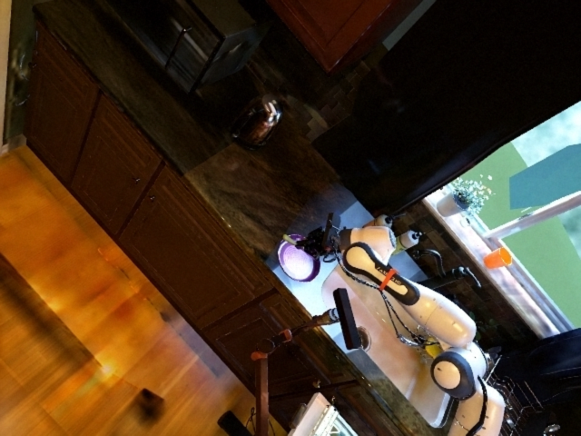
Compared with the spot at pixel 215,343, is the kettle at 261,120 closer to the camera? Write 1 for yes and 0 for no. 1
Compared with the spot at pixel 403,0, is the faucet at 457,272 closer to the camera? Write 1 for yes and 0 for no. 0
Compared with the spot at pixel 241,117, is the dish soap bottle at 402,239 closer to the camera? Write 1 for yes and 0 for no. 0
